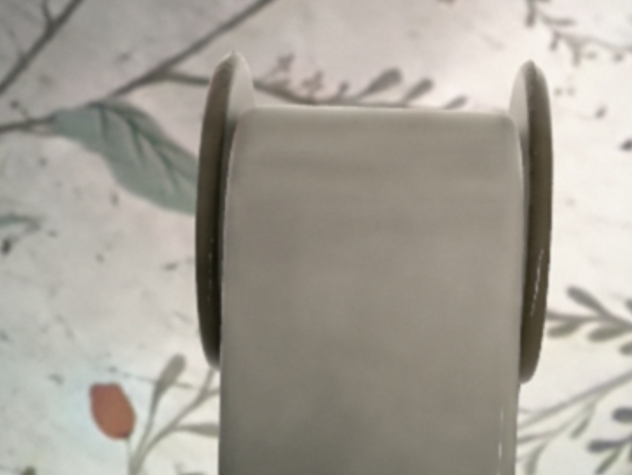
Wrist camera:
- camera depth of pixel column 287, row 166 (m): 0.09
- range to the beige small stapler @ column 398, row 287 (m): 0.09
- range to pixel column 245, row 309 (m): 0.09
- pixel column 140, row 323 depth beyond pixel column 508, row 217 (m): 0.11
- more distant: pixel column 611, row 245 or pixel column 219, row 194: pixel column 611, row 245
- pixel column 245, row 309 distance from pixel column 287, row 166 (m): 0.01
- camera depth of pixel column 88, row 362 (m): 0.20
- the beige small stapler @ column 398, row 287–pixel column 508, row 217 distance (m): 0.01
